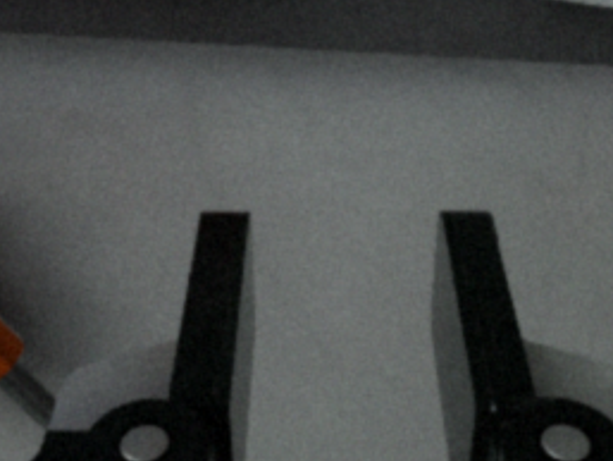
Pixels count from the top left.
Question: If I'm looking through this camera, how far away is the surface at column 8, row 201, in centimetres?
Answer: approximately 20.7 centimetres

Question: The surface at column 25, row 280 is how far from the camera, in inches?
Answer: approximately 8.4 inches

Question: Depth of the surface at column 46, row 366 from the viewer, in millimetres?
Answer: approximately 221 millimetres

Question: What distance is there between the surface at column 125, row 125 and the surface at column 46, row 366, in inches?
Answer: approximately 2.2 inches

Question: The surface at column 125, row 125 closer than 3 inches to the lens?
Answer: no

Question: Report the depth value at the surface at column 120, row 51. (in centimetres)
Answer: approximately 20.6 centimetres

